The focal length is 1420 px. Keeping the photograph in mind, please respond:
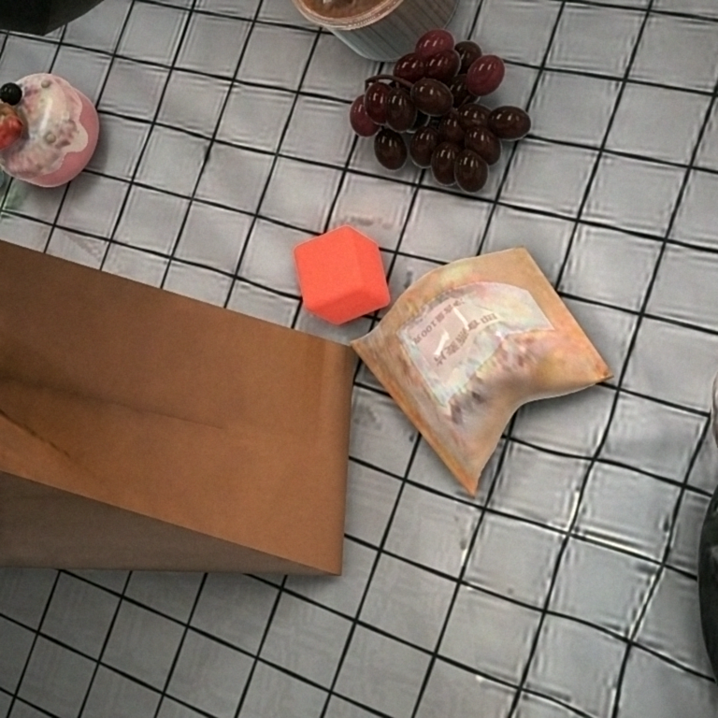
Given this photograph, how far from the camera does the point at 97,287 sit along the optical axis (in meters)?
0.581

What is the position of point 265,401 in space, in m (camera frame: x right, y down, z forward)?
(-0.046, 0.021, 0.695)

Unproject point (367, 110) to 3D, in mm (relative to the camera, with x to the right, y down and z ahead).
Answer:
(5, -131, 753)

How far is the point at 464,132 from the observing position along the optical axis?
74.7cm

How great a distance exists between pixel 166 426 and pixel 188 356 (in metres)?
0.033

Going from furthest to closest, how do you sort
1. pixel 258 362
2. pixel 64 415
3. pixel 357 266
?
pixel 357 266, pixel 258 362, pixel 64 415

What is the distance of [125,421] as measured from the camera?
0.619 m

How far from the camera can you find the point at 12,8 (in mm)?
285

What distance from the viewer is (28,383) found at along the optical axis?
1.907ft

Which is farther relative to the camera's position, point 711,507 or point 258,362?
point 258,362

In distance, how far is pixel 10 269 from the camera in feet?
1.772

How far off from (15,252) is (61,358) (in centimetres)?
6.5

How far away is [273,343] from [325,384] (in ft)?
0.177

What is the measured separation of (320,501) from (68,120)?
11.69 inches

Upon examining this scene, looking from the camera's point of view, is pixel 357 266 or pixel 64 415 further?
pixel 357 266

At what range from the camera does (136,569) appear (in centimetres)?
79.6

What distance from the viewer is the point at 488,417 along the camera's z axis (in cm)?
68.7
